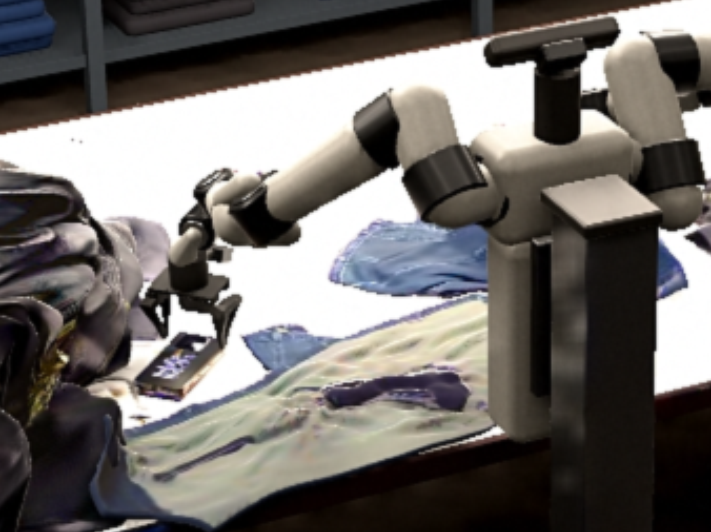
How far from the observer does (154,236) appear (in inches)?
190.49

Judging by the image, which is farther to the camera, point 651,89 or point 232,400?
point 232,400

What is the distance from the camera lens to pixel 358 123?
3977 mm

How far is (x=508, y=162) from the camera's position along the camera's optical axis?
3.937 metres

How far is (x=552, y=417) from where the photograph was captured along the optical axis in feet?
13.269

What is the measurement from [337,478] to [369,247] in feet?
2.370

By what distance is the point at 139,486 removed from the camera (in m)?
4.176

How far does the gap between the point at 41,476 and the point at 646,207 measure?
0.891 meters

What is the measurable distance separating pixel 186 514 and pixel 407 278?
0.738 metres

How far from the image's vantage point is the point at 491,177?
3.952 meters

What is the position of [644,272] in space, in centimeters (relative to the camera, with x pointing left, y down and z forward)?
(-35.8, 0.8, 389.7)

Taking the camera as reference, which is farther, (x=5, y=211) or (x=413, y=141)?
(x=5, y=211)

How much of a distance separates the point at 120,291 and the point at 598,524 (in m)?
0.817

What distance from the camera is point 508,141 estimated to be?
3.967 metres

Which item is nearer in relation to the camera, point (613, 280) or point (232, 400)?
point (613, 280)

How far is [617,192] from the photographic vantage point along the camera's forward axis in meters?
3.918

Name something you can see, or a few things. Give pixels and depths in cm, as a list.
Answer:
- black phone (192, 362): 448.8 cm
- grey-green garment (251, 459): 422.9 cm

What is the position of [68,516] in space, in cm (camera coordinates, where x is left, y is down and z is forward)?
(37.4, 32.6, 412.3)
